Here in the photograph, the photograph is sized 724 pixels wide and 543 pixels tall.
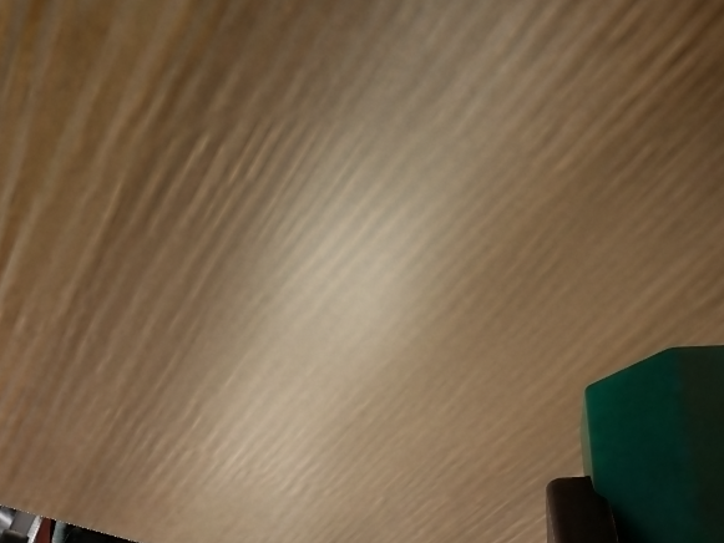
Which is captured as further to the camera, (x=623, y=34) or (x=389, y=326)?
(x=389, y=326)

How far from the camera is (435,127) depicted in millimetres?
213

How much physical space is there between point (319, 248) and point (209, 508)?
0.134 m

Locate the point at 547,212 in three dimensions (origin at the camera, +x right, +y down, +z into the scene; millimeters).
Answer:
(37, -12, 228)

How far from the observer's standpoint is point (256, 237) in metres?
0.245

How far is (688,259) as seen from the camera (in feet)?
0.766

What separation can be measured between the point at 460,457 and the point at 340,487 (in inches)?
1.59

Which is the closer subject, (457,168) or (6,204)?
(457,168)

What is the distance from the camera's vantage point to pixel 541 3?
0.188m

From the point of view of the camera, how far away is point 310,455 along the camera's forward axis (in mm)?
317

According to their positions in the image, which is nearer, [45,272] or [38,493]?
[45,272]

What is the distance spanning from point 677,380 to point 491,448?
15.8 centimetres

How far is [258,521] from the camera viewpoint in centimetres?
35.2

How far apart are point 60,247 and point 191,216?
0.034 m

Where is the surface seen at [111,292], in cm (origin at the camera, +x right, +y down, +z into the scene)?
(-5.7, 0.5, 26.7)

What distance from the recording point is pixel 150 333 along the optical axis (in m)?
0.279

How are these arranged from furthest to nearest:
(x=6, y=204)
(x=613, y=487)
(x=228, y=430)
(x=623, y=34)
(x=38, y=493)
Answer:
1. (x=38, y=493)
2. (x=228, y=430)
3. (x=6, y=204)
4. (x=623, y=34)
5. (x=613, y=487)

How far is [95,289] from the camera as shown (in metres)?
0.267

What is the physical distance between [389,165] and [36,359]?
120mm

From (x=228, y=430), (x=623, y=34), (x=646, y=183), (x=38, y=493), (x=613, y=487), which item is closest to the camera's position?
(x=613, y=487)

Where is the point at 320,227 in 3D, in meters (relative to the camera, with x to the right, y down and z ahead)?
(-0.008, -0.009, 0.240)

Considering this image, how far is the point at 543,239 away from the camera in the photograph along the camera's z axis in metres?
0.234

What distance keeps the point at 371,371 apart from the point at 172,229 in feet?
0.209
